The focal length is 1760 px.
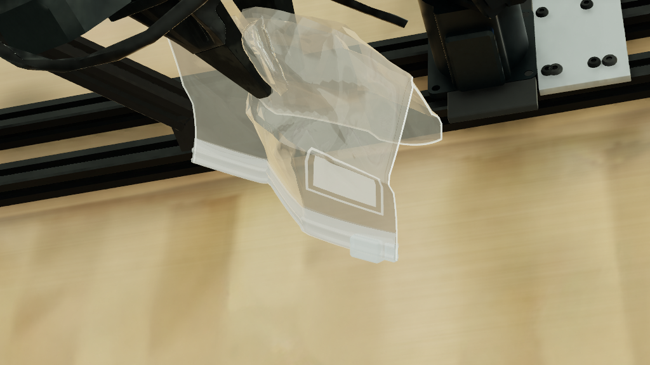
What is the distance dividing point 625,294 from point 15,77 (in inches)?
18.77

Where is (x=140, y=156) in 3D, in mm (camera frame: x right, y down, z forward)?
(-112, -16, 1068)

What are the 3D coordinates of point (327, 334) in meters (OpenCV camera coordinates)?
(0.001, 0.082, 0.952)

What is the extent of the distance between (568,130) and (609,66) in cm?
4.4

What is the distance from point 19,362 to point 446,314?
0.25 metres

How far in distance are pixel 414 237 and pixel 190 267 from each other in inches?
5.21

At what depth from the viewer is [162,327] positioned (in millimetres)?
987

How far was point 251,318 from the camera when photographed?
975 millimetres

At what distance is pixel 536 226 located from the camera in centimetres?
97.0

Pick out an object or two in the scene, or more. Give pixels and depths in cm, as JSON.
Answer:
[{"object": "clear plastic bag", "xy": [338, 173], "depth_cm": 75.9}]

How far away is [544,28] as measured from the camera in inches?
41.33

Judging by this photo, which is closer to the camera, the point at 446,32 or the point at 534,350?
the point at 534,350

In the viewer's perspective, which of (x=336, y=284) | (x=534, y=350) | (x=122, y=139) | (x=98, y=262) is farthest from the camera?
(x=122, y=139)

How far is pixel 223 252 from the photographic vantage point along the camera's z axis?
101.8 cm

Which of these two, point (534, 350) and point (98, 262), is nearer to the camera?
point (534, 350)

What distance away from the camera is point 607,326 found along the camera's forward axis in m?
0.91

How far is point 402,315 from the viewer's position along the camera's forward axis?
948mm

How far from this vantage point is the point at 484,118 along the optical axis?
103.4cm
